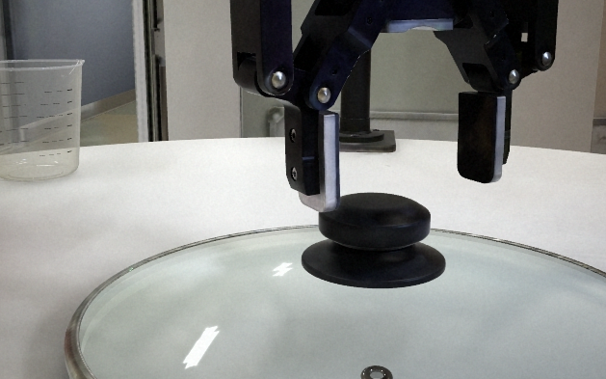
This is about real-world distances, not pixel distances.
Going straight from pixel x=540, y=122 to pixel x=140, y=109 covers 34.9 inches.
Measured from the camera, the closer of pixel x=326, y=195 and pixel x=364, y=188 is pixel x=326, y=195.
Relative to the camera, pixel x=239, y=80 sits at a depth of 11.1 inches.
The range from the camera to pixel x=140, y=109 is 71.8 inches.
